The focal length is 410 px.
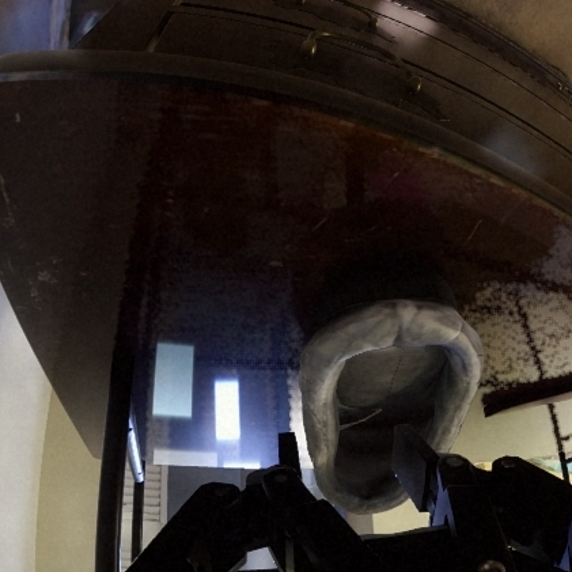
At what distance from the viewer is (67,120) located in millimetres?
104

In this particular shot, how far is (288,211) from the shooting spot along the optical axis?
0.146 metres

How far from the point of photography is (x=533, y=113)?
331mm

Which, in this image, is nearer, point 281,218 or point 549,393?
point 281,218

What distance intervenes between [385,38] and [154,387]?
0.317m

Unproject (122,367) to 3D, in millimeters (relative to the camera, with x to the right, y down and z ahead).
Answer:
(-92, 43, 213)

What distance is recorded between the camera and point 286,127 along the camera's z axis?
117 millimetres

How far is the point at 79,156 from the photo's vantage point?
0.116 metres

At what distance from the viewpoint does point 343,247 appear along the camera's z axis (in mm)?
164

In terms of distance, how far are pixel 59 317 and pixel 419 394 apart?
0.207 metres

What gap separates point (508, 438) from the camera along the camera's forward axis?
1.574ft

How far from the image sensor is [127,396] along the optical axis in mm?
205

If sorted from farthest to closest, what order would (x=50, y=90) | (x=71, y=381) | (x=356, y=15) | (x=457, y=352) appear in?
(x=356, y=15) > (x=71, y=381) > (x=457, y=352) > (x=50, y=90)

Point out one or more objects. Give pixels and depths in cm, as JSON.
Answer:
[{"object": "grey slipper", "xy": [363, 390], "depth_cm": 21.7}]

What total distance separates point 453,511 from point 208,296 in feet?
0.449

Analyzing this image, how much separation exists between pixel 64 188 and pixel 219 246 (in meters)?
0.063

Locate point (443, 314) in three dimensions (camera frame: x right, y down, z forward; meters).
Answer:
(0.061, 0.009, 0.149)

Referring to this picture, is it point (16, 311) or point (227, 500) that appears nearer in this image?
point (227, 500)
